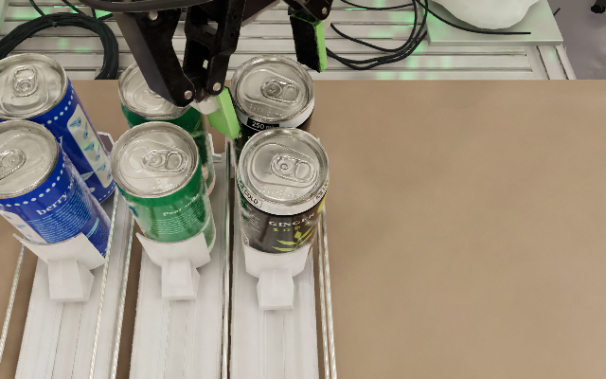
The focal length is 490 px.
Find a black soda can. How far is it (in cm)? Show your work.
Pixel: (277, 156)
Edges: (236, 188), (325, 196)
Span in the image = √((325 − 236)² + (196 − 188)²) = 89 px
Physical span ≈ 5.3 cm
Distance = focal length × physical span / span in the image = 490 × 5.3 / 89 = 29.2 cm
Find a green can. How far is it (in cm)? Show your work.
Pixel: (164, 171)
Edges: (123, 198), (205, 181)
Span in the image = √((205 − 123)² + (198 − 181)²) = 84 px
Physical span ≈ 5.0 cm
Distance = focal length × physical span / span in the image = 490 × 5.0 / 84 = 29.2 cm
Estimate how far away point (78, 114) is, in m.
0.325
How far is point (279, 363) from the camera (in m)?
0.365
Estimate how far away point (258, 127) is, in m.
0.307
